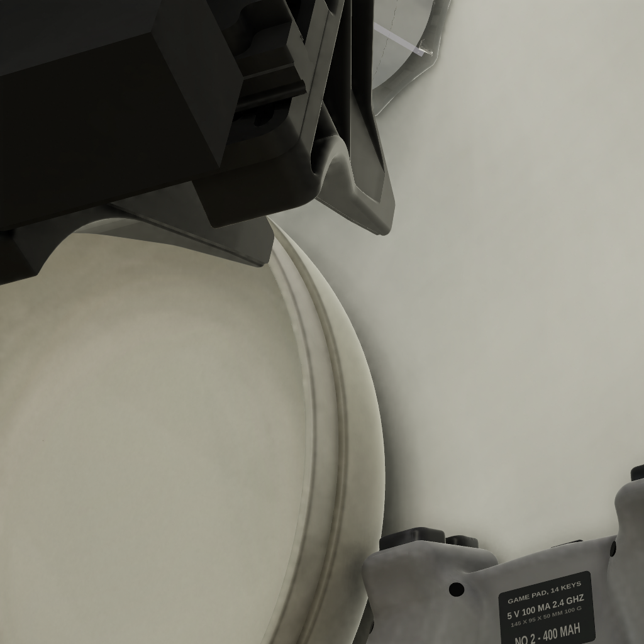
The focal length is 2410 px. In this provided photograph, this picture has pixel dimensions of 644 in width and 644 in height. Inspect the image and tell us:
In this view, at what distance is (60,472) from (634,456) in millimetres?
209

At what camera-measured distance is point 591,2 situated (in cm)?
71.8

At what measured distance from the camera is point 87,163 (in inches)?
14.35

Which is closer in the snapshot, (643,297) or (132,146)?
(132,146)

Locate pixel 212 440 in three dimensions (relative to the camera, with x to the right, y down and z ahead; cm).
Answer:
(-3.4, 3.7, 74.4)

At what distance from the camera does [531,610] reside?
639 mm

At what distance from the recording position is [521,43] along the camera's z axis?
2.399 ft

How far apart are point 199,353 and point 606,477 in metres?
0.150

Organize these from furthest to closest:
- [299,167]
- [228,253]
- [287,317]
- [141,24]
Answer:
[287,317], [228,253], [299,167], [141,24]

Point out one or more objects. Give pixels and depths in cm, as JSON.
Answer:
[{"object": "round beige dish", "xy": [363, 492], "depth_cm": 67.4}]

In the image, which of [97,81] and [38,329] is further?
[38,329]

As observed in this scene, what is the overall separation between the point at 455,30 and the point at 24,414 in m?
0.193

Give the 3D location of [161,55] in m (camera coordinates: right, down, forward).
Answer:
(-0.023, -0.039, 0.351)

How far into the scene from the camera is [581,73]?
0.713 metres

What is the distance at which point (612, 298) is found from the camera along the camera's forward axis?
68.4cm

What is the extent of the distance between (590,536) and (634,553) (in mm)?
52

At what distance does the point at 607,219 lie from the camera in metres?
0.693

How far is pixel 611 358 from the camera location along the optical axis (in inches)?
26.72
